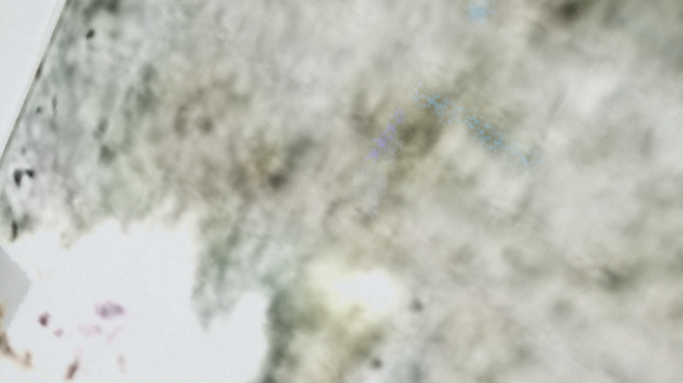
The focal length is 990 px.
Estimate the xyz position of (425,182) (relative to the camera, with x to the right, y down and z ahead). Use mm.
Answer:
(25, -3, 296)

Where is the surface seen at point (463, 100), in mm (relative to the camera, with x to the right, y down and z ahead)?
(35, -26, 286)

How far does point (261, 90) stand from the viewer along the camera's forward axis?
0.303 metres

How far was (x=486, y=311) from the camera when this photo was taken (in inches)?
11.82

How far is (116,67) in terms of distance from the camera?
0.314 m

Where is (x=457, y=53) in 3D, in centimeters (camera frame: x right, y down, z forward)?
(3.3, -3.9, 28.3)

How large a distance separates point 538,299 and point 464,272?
0.073 feet

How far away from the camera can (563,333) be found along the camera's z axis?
0.295 metres

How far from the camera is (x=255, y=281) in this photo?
319mm

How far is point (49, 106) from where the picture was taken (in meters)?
0.325

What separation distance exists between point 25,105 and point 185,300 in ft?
0.283

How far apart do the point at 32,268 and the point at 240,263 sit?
0.266ft

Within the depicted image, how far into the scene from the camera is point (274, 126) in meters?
0.304

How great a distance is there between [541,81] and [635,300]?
6.8 centimetres

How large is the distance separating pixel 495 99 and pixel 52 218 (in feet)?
0.515

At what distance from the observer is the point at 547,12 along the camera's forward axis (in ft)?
0.900

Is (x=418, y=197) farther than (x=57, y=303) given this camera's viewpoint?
No

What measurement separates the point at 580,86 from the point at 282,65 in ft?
0.284

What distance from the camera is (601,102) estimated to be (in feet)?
0.906
